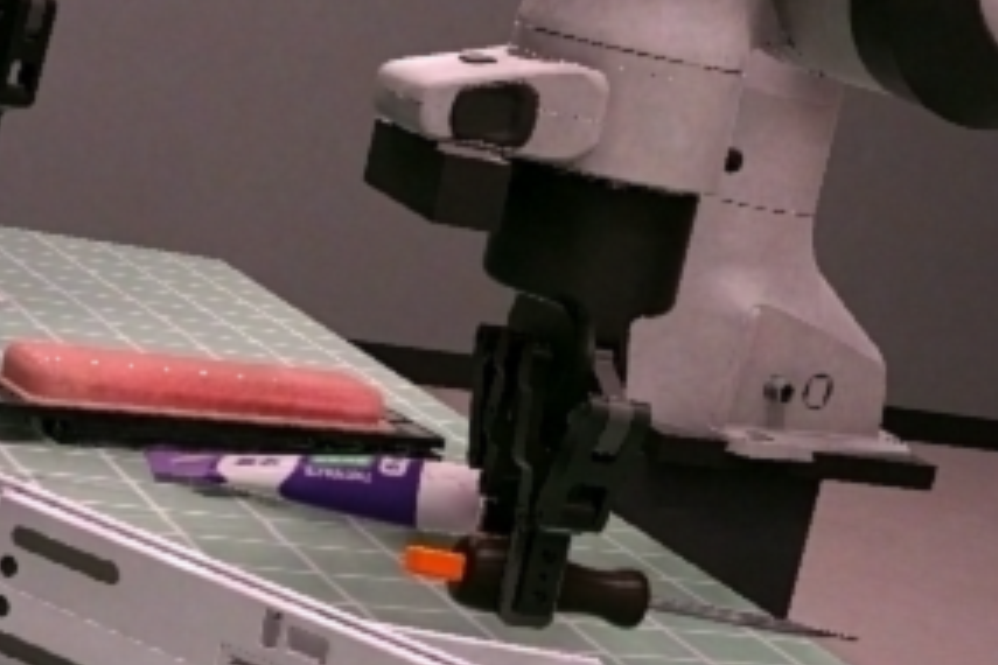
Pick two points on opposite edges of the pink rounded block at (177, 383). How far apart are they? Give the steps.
Physical size ≈ 19.7 cm
Edges: (0, 365), (385, 404)
Size in pixels = √((385 - 0)² + (404 - 365)²) = 387 px
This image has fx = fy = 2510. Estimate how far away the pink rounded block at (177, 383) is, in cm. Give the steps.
Distance = focal length × physical size / size in pixels = 2510 × 19.7 / 387 = 127.8 cm
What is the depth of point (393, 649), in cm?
76.2
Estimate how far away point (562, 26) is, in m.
0.896
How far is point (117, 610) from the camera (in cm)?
81.0
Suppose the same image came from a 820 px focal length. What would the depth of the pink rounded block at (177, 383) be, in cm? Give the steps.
Distance = focal length × physical size / size in pixels = 820 × 19.7 / 387 = 41.7 cm
